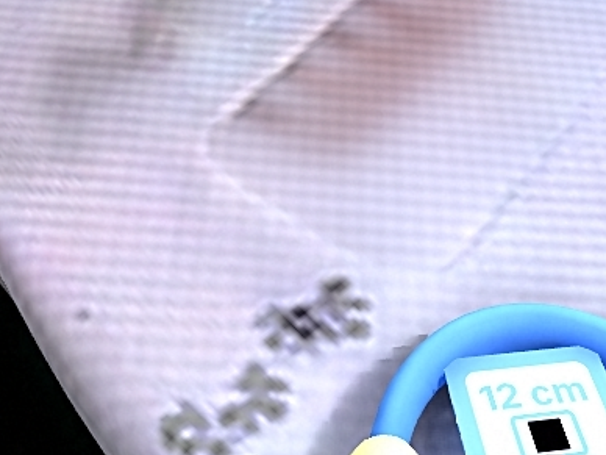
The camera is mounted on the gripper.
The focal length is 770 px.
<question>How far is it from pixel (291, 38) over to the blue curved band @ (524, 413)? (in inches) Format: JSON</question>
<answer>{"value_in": 6.4}</answer>
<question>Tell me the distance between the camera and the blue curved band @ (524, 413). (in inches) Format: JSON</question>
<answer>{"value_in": 7.1}</answer>
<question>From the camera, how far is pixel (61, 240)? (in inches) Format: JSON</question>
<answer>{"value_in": 9.4}</answer>
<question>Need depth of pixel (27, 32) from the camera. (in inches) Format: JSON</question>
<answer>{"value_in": 11.3}</answer>
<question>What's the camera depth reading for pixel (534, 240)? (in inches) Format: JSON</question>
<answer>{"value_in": 9.1}</answer>
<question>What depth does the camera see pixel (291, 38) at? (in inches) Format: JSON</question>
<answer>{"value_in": 11.2}</answer>
